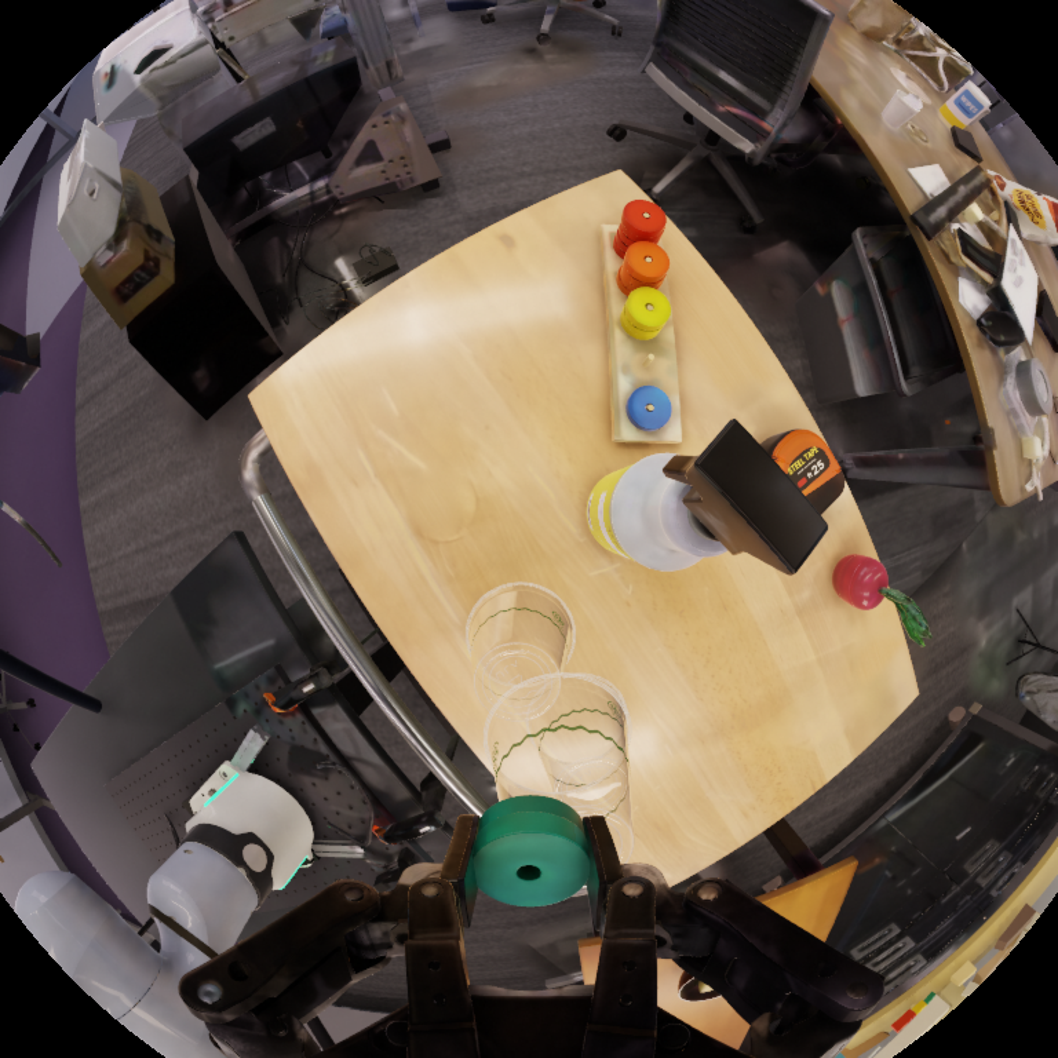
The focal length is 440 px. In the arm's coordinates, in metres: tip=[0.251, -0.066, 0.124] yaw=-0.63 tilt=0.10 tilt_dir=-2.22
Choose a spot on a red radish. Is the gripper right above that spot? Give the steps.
Red radish: at (864, 591)
Where the gripper would land: (530, 728)
Offset right in the image ≈ 0.304 m
Offset up in the image ≈ 0.043 m
Image right, in the arm's axes = (cos(yaw), sin(yaw)) = (cos(-0.63), sin(-0.63)) = (0.808, -0.589)
Image up, in the arm's axes = (-sin(yaw), cos(yaw)) = (0.589, 0.808)
Move = offset right · image right + offset up · image up = 0.304 · (0.808, -0.589) + 0.043 · (0.589, 0.808) = (0.271, -0.144) m
New position = tip + move = (0.251, -0.066) + (0.271, -0.144) = (0.522, -0.210) m
Length of the move = √(0.271² + (-0.144)²) = 0.307 m
Lined up (within 0.02 m)? 0.307 ≥ 0.02, so no
